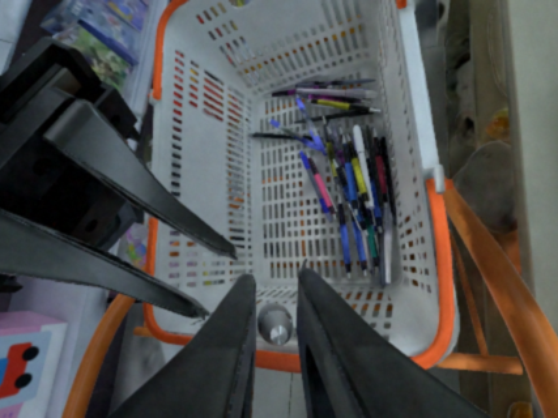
Input: Find the real distance, not the image one, between the packaged toy at pixel (118,39) and the orange cart at pixel (533,346).
Output: 112.4 cm
Input: Depth to the orange cart at pixel (533,346), please.
Output: 18.3 cm
Input: Please tell me the depth of the white basket at pixel (205,135) as seen from the camera.
Output: 47.9 cm
Input: how far away is the packaged toy at pixel (118,39) from the camera in this shot
Output: 86.2 cm
